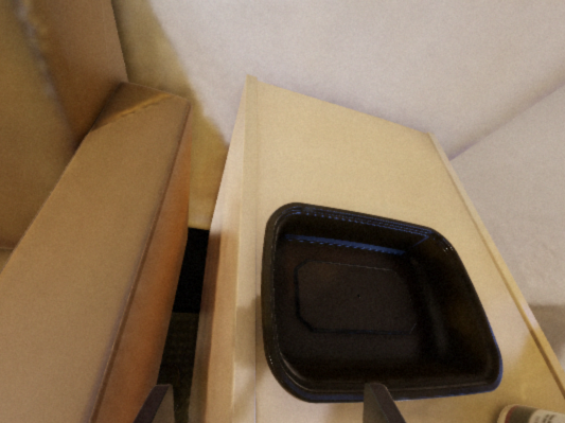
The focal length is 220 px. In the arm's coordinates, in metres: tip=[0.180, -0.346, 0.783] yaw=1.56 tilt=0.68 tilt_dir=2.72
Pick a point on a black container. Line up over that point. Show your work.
Black container: pixel (413, 335)
Spot straight below the gripper: (194, 343)
Gap right in the picture ≈ 0.184 m
Gap up in the picture ≈ 0.021 m
Picture right, in the arm's axes = (cos(yaw), sin(yaw)) = (cos(1.56), sin(1.56)) = (0.011, 1.000)
Picture up, in the arm's axes = (-sin(yaw), cos(yaw)) = (-1.000, 0.011)
Move = gap right * picture right + gap up * picture up = 0.184 * (0.011, 1.000) + 0.021 * (-1.000, 0.011) = (-0.019, 0.184) m
Goal = tip + move = (0.180, -0.346) + (-0.019, 0.184) = (0.161, -0.162) m
Distance to move = sqrt((-0.019)^2 + 0.184^2) = 0.185 m
Lined up before the move (within 0.02 m)? 0.185 >= 0.02, so no
